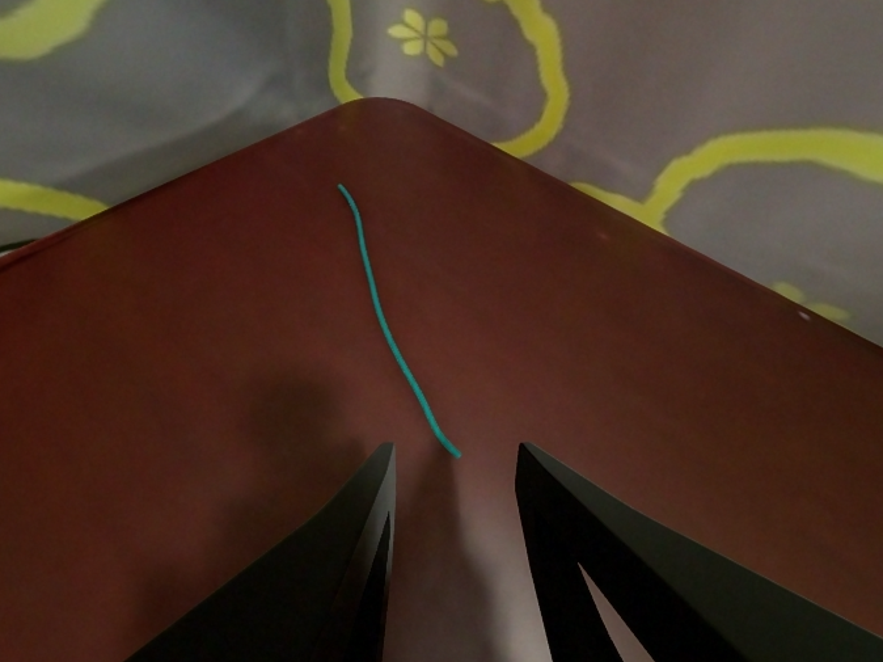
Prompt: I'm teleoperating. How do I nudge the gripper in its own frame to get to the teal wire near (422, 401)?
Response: Left by 0.01 m, down by 0.02 m and forward by 0.06 m

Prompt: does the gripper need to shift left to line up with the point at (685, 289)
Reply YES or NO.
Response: NO

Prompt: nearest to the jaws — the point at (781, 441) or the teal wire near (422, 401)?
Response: The teal wire near (422, 401)

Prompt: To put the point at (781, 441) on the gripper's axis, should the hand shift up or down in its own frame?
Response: Down

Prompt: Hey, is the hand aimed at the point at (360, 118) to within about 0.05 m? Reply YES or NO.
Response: NO

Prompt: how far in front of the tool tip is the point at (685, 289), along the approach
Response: ~0.12 m

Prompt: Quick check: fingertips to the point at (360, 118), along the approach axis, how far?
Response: ~0.23 m

